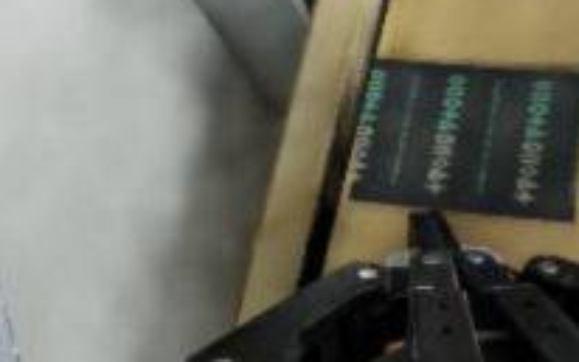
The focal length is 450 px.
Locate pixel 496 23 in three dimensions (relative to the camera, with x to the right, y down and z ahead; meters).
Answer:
(0.092, -0.065, 0.202)

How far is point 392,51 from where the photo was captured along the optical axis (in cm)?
21.2

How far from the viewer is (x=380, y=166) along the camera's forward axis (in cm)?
18.9

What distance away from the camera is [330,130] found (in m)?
0.298

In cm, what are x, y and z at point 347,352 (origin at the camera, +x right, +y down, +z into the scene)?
(1.7, 4.8, 11.8)

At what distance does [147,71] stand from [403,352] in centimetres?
33.2

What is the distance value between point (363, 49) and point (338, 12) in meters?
0.029

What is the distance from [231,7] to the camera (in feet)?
1.350

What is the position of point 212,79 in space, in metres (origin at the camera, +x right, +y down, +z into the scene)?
(-0.061, -0.082, 0.451)

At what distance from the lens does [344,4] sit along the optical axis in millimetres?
329

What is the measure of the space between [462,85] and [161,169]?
0.875ft

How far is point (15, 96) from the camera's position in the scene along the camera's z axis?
0.938ft

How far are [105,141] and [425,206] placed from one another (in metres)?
0.243

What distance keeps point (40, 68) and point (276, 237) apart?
0.160 metres

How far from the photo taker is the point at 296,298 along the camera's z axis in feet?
0.345

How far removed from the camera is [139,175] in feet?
1.222

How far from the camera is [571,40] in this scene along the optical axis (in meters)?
0.188

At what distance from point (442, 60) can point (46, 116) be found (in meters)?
0.228
